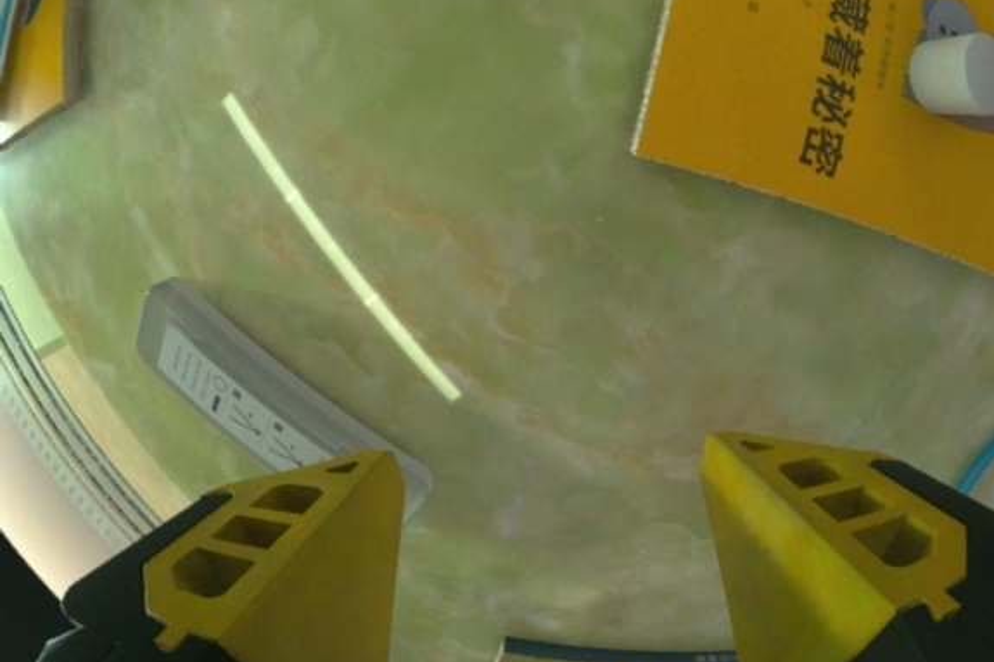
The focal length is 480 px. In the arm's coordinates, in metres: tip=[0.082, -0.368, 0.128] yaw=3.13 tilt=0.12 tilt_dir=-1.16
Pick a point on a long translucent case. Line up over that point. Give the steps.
Long translucent case: at (182, 336)
Spot straight below the gripper: (555, 338)
Gap right in the image ≈ -0.139 m
Gap up in the image ≈ 0.007 m
Image right, in the arm's axes = (cos(yaw), sin(yaw)) = (cos(3.13), sin(3.13)) = (-1.000, 0.012)
Image up, in the arm's axes = (-sin(yaw), cos(yaw)) = (-0.012, -1.000)
Move = gap right × image right + gap up × image up = -0.139 × (-1.000, 0.012) + 0.007 × (-0.012, -1.000) = (0.139, -0.009) m
Target = tip + move = (0.082, -0.368) + (0.139, -0.009) = (0.221, -0.377) m
Length of the move = √(0.139² + (-0.009)²) = 0.139 m
Lined up before moving (within 0.02 m)? 0.139 ≥ 0.02, so no
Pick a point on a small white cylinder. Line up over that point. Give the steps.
Small white cylinder: at (962, 63)
Spot straight below the gripper: (555, 338)
Gap right in the image ≈ 0.115 m
Gap up in the image ≈ 0.089 m
Image right, in the arm's axes = (cos(yaw), sin(yaw)) = (cos(3.13), sin(3.13)) = (-1.000, 0.012)
Image up, in the arm's axes = (-sin(yaw), cos(yaw)) = (-0.012, -1.000)
Move = gap right × image right + gap up × image up = 0.115 × (-1.000, 0.012) + 0.089 × (-0.012, -1.000) = (-0.116, -0.088) m
Target = tip + move = (0.082, -0.368) + (-0.116, -0.088) = (-0.034, -0.456) m
Length of the move = √((-0.116)² + (-0.088)²) = 0.146 m
Lined up before moving (within 0.02 m)? 0.146 ≥ 0.02, so no
